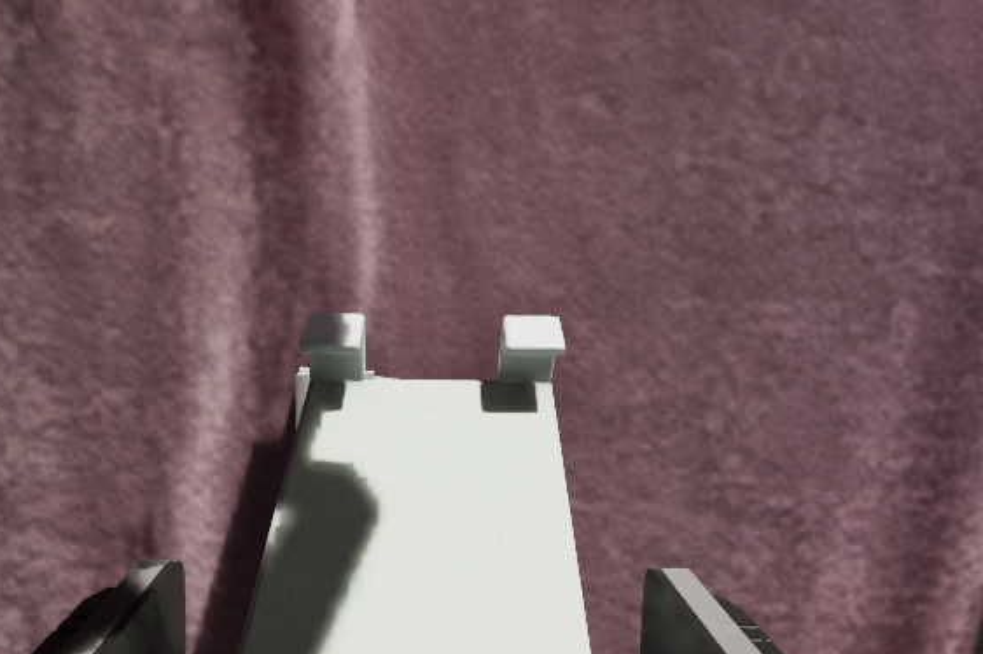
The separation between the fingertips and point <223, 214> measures 11.6 cm.
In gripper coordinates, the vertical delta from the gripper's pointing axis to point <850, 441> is 1.4 cm up.
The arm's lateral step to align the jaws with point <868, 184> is 12.1 cm to the right.
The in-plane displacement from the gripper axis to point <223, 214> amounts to 5.2 cm to the left and 7.7 cm up.
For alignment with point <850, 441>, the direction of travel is right.
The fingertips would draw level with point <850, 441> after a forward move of 6.7 cm.
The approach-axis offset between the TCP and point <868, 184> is 6.7 cm.
